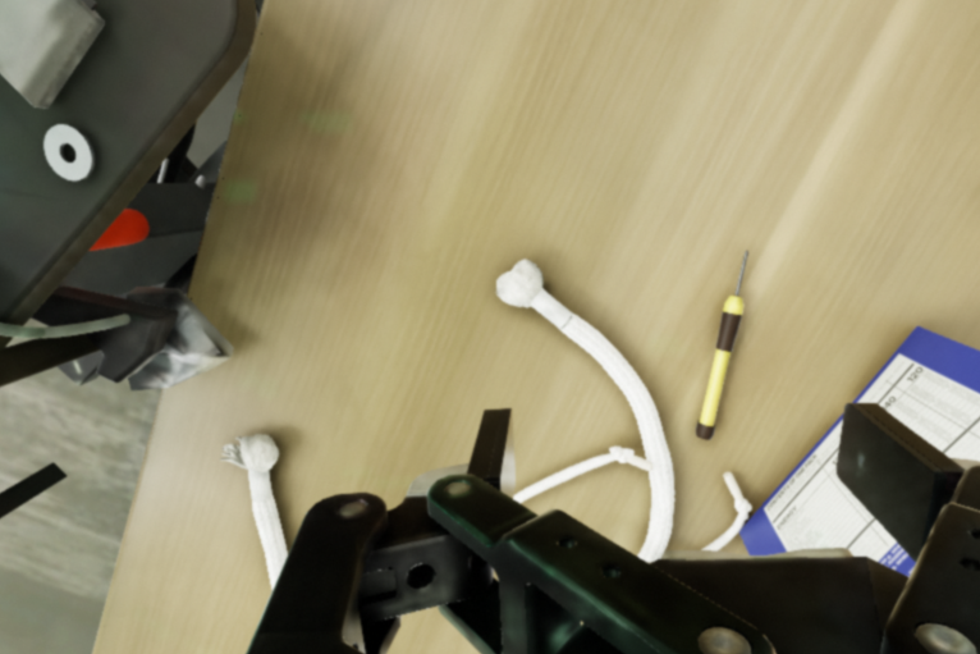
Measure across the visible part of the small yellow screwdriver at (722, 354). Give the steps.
Real size: about 10.7 cm
Edges: (703, 438), (746, 251)
Size in pixels = sqrt((746 - 703)^2 + (438 - 251)^2) = 192 px
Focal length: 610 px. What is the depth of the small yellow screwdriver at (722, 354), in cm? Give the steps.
Depth = focal length * real size / size in pixels = 610 * 10.7 / 192 = 34.0 cm
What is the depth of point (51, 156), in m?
0.225
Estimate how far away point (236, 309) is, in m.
0.342
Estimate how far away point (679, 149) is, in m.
0.317
